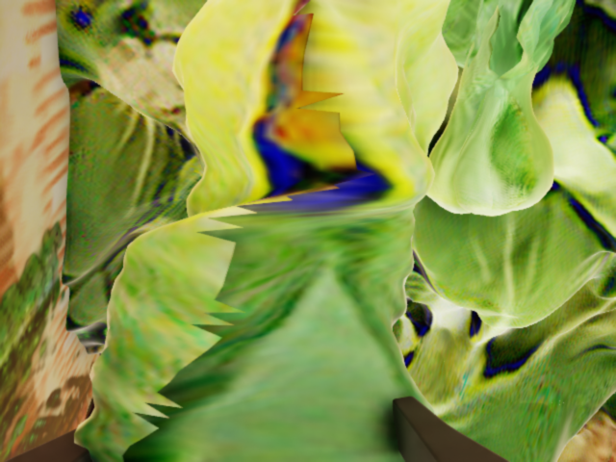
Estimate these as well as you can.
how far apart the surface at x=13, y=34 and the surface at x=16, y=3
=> Looks like 1.1 centimeters.
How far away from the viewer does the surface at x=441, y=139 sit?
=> I'd say 20.2 centimeters.
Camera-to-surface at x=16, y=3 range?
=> 15.9 centimeters.
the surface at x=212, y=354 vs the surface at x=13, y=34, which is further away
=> The surface at x=13, y=34 is deeper.
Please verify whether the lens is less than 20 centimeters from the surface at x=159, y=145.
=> no
